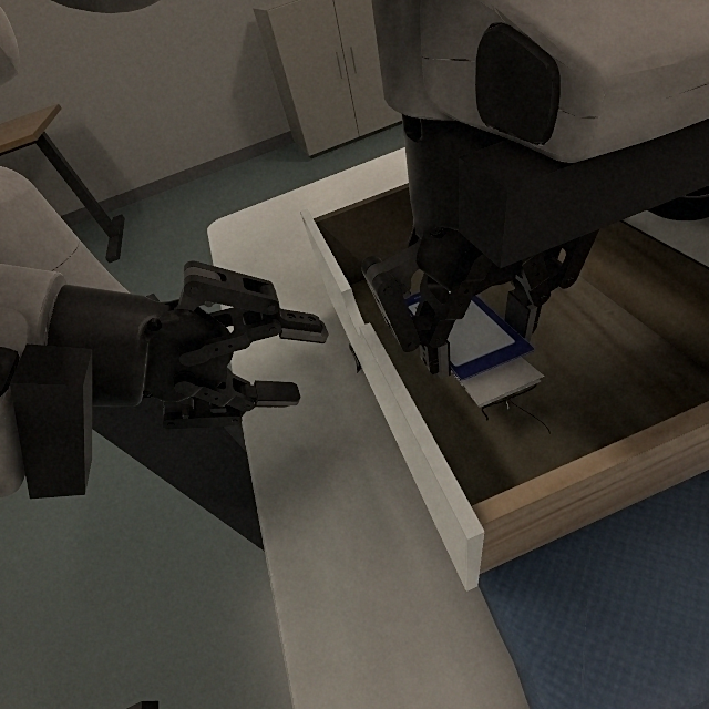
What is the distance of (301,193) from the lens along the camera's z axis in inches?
29.75

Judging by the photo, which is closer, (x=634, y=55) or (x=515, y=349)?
(x=634, y=55)

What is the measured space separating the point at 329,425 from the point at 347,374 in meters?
0.065

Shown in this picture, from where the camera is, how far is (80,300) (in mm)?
218

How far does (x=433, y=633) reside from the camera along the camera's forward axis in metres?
0.257

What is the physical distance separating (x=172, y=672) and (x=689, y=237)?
1230mm

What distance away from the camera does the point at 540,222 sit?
10.8 centimetres

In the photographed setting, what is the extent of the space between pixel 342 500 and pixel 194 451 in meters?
0.396

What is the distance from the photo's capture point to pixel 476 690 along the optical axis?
9.22 inches

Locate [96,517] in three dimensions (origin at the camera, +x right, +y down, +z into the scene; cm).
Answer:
(-82.2, 52.1, 121.4)

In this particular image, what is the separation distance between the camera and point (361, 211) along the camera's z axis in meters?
0.371

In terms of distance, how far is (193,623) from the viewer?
957mm

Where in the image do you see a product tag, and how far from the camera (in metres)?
(487, 350), 0.263 metres

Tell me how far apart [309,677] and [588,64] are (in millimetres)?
338

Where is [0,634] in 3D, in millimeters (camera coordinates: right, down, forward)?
(-967, 764, 1040)

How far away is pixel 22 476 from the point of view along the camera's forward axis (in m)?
0.196

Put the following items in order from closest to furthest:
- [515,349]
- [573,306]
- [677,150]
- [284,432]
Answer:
1. [677,150]
2. [515,349]
3. [573,306]
4. [284,432]

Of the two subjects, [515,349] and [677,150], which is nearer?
[677,150]
